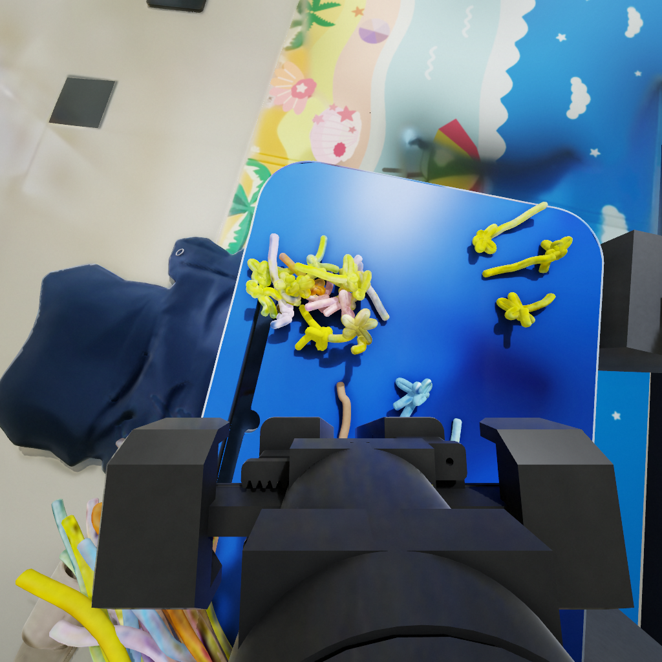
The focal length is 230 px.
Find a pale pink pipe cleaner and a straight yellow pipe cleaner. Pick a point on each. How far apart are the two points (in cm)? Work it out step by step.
Pale pink pipe cleaner: pixel (143, 644), depth ≈ 17.4 cm
Straight yellow pipe cleaner: pixel (32, 585), depth ≈ 16.2 cm
Difference in the image plane ≈ 9.0 cm
Depth difference = 17.4 - 16.2 = 1.2 cm
Straight-line distance = √(difference in the image plane² + depth difference²) = √(9.0² + 1.2²) = 9.1 cm
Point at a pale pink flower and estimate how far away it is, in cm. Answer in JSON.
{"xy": [333, 300], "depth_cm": 23.4}
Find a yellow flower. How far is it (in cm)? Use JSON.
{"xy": [350, 284], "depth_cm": 21.9}
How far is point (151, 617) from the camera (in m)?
0.180
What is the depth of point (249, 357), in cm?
41.3
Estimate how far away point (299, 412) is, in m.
0.234
